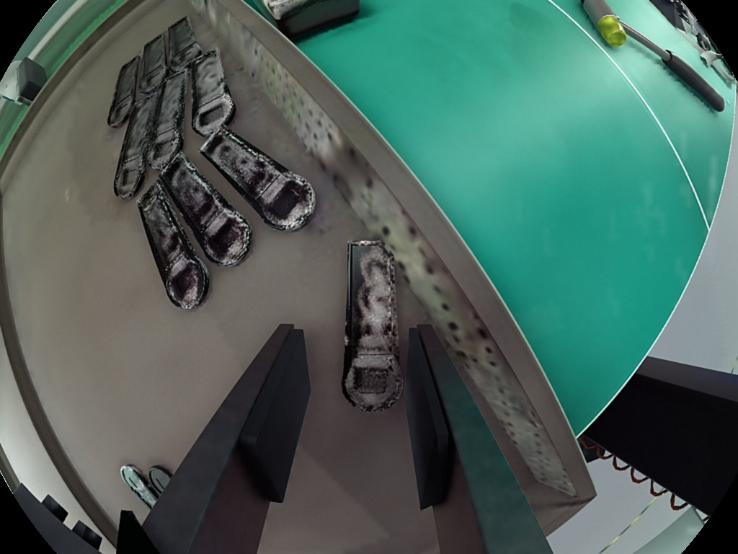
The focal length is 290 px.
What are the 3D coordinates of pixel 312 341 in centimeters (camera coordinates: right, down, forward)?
(-1.9, 2.1, 9.2)

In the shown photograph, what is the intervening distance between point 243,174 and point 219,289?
0.042 meters

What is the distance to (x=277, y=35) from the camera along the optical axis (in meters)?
0.077

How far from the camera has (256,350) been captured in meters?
0.092

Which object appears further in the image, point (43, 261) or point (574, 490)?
point (43, 261)

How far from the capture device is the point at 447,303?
8.0 cm

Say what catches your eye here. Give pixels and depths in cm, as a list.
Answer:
- dark elongated slab [379,352]: 9.0 cm

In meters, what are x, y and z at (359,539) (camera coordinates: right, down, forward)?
(-0.004, 0.113, 0.088)

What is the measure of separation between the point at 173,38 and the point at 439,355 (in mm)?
206

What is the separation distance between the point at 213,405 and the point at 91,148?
15.6cm

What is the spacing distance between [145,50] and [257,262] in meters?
0.163

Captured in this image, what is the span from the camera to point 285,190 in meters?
0.092

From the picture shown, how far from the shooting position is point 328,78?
7.7cm

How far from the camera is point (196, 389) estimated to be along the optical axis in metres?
0.091

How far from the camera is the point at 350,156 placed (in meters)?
0.079

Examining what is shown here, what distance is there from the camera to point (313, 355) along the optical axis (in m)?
0.092
